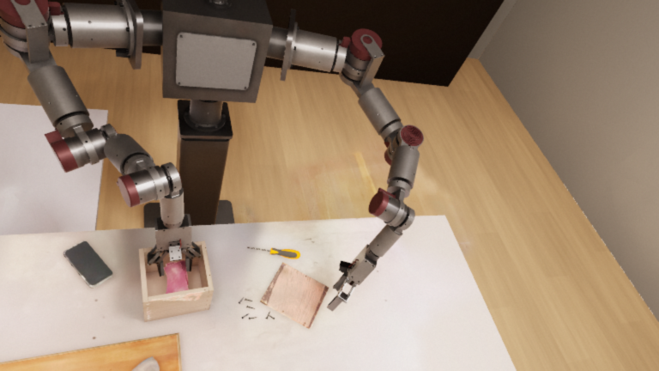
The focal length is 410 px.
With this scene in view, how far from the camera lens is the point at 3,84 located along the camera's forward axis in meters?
2.23

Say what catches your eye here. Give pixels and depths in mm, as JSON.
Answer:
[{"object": "black phone", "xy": [99, 273], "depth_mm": 1132}]

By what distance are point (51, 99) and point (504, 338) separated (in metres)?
2.25

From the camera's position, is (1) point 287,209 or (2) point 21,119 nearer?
(2) point 21,119

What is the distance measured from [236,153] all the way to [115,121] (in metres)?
0.68

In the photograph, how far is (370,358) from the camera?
1.23 metres

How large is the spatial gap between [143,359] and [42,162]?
2.677 ft

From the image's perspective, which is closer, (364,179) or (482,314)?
(482,314)

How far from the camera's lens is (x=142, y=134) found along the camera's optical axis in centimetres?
230.9

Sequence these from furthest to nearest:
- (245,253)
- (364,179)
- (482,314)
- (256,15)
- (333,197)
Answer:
(364,179) > (333,197) > (482,314) > (245,253) > (256,15)

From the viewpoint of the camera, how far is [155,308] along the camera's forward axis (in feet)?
3.46

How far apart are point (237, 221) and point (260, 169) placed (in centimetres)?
39.3

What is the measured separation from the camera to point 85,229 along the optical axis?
1.31 meters

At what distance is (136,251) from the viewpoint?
3.982 ft

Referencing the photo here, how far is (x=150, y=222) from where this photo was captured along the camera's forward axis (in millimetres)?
1960

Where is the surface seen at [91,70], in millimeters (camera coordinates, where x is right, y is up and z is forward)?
(-1429, 687, 2486)

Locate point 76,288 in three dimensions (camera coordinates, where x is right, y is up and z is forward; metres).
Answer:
(-0.672, -0.275, 1.102)

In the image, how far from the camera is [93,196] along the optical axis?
4.549ft
